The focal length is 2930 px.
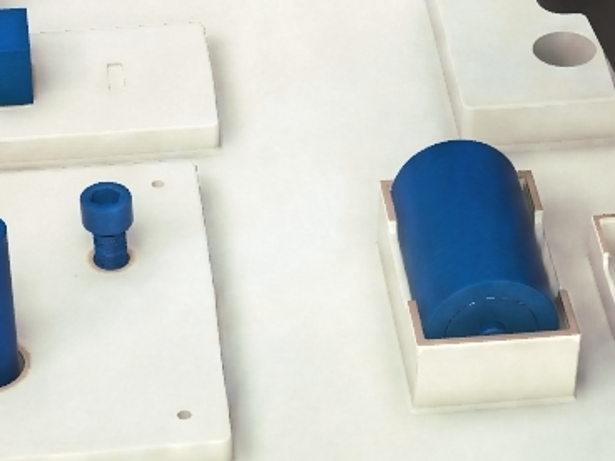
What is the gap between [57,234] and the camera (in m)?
0.733

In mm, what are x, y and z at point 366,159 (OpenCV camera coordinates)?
(16, -19, 772)

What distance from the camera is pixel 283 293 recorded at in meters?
0.727

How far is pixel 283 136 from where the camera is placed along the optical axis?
781mm

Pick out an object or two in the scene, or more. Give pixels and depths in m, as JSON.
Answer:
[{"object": "small blue fastener", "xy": [106, 229], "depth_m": 0.712}, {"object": "large blue cylinder", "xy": [487, 269], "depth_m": 0.681}]

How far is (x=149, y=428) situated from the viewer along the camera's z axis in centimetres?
67.4

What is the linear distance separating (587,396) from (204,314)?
94 millimetres

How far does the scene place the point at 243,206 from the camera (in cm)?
75.6

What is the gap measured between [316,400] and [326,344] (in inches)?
0.81

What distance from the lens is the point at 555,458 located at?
678 mm

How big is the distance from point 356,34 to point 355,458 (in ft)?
0.585

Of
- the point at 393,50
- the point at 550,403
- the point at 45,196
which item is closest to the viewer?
the point at 550,403

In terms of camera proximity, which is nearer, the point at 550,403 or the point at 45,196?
the point at 550,403

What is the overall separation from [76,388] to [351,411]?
6.5 centimetres

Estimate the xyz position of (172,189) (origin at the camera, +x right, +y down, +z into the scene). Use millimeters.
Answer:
(-34, -10, 747)

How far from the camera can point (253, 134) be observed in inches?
30.78

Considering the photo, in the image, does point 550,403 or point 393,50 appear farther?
point 393,50

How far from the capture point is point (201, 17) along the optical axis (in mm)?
828
